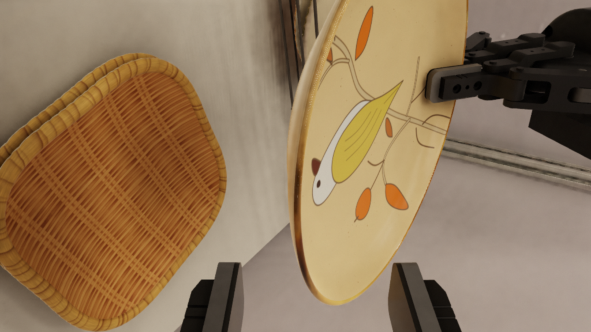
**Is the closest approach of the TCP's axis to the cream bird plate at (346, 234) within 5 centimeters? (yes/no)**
No.

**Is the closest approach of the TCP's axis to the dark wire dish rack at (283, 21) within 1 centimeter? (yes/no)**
No.

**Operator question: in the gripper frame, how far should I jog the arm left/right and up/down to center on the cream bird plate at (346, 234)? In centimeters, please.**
It's 2.3 centimeters right and 6.4 centimeters down in the gripper's frame.

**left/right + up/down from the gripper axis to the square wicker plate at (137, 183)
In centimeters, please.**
The in-plane displacement from the gripper axis to the square wicker plate at (137, 183) amounts to 14.5 centimeters left and 10.8 centimeters down.

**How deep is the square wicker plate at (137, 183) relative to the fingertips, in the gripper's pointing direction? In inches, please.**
9.3 inches ahead.

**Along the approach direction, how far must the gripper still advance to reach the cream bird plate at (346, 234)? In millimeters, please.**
109 millimeters along the approach axis.

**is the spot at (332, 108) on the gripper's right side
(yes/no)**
Yes.

